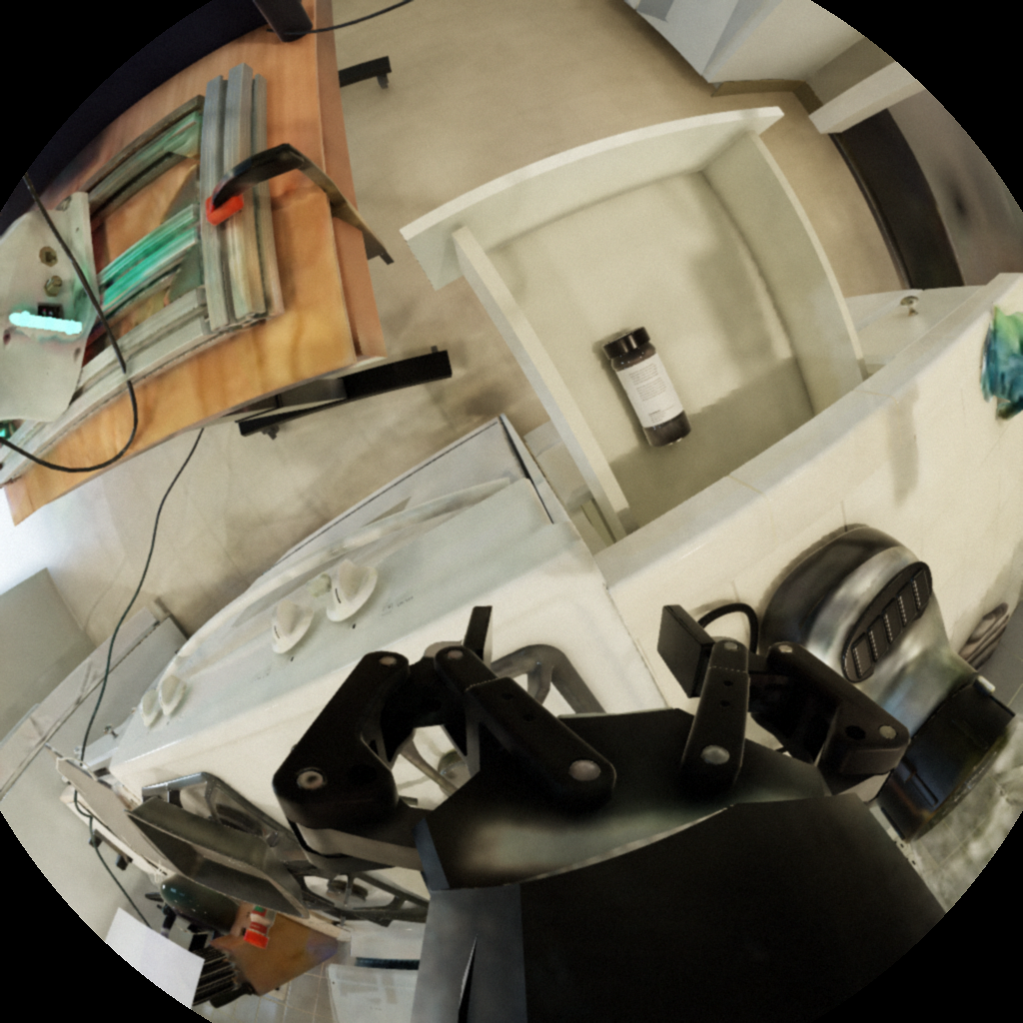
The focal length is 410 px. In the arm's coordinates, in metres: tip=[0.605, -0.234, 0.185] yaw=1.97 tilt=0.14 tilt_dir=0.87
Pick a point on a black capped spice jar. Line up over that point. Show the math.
Black capped spice jar: at (640, 380)
Going straight down, the gripper lands at: (546, 538)
Offset right in the image ≈ 0.096 m
Offset up in the image ≈ 0.103 m
Image right, in the arm's axes = (cos(yaw), sin(yaw)) = (cos(1.97), sin(1.97)) = (-0.389, 0.921)
Image up, in the arm's axes = (-sin(yaw), cos(yaw)) = (-0.921, -0.389)
Move = offset right × image right + offset up × image up = 0.096 × (-0.389, 0.921) + 0.103 × (-0.921, -0.389) = (-0.132, 0.048) m
New position = tip + move = (0.605, -0.234) + (-0.132, 0.048) = (0.473, -0.186) m
Length of the move = √((-0.132)² + 0.048²) = 0.140 m
Lined up to begin with (within 0.02 m)? 0.140 ≥ 0.02, so no
